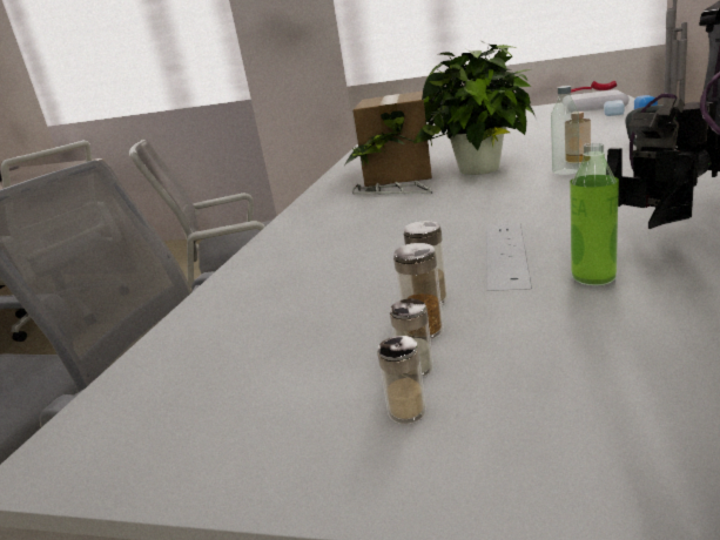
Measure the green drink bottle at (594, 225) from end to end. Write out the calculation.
Physical span: about 21.1 cm
Endpoints: (594, 143), (594, 285)
Apparent span = 285 - 143 = 142 px
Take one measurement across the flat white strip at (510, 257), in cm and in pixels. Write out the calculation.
Physical span: about 6.9 cm
Endpoints: (486, 257), (526, 257)
Apparent span = 526 - 486 = 40 px
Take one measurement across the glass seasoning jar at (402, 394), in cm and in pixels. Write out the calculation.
Physical span: about 4.2 cm
Endpoints: (385, 397), (423, 391)
Apparent span = sqrt((423 - 385)^2 + (397 - 391)^2) = 38 px
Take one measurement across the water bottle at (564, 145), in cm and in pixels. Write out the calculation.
Physical span: about 20.4 cm
Endpoints: (564, 93), (564, 174)
Apparent span = 174 - 93 = 81 px
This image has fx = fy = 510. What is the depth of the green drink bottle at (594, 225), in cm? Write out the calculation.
Distance from the camera = focal length * physical span / apparent span = 510 * 21.1 / 142 = 75.8 cm
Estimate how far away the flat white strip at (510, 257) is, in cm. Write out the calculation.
Distance from the camera = focal length * physical span / apparent span = 510 * 6.9 / 40 = 88.0 cm
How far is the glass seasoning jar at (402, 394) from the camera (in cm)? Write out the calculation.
Distance from the camera = focal length * physical span / apparent span = 510 * 4.2 / 38 = 56.4 cm
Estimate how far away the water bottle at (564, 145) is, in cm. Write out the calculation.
Distance from the camera = focal length * physical span / apparent span = 510 * 20.4 / 81 = 128.4 cm
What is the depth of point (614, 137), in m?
1.644
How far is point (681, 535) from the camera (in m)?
0.394
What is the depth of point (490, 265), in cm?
89.0
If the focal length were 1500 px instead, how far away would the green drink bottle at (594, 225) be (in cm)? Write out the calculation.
Distance from the camera = focal length * physical span / apparent span = 1500 * 21.1 / 142 = 222.9 cm
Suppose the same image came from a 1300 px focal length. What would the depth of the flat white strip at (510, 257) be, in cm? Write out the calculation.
Distance from the camera = focal length * physical span / apparent span = 1300 * 6.9 / 40 = 224.2 cm
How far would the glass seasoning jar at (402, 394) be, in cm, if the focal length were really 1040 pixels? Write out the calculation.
Distance from the camera = focal length * physical span / apparent span = 1040 * 4.2 / 38 = 114.9 cm
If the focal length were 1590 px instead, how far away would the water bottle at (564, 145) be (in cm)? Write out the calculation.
Distance from the camera = focal length * physical span / apparent span = 1590 * 20.4 / 81 = 400.4 cm
